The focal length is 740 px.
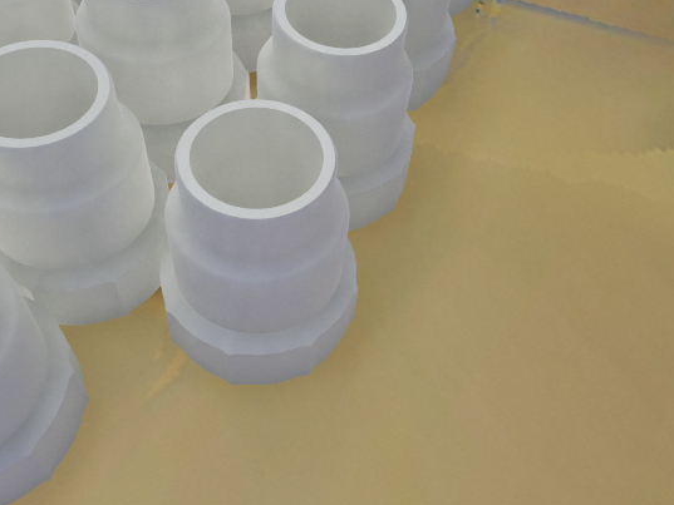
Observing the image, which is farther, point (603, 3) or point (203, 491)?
point (603, 3)

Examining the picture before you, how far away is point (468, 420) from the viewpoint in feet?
0.55

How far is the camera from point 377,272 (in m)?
0.19

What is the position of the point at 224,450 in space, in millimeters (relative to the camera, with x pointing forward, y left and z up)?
(161, 24, -43)

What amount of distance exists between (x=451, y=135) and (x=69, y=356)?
122 millimetres

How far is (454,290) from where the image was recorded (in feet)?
0.61

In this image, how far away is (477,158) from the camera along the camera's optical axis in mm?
212

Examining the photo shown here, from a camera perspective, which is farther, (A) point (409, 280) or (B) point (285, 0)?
(A) point (409, 280)

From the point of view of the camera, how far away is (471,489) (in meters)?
0.16

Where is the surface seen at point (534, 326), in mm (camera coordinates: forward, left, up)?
(183, -49, -18)

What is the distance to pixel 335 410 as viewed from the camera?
168 millimetres

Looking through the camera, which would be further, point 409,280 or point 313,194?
point 409,280

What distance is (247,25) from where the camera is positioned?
0.21 metres

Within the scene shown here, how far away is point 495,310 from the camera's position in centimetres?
18.5

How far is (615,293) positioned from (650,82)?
8.5 cm

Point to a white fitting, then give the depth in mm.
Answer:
[249, 188], 161 mm

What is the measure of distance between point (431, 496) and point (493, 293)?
2.14 inches

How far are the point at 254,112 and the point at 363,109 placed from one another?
0.03 meters
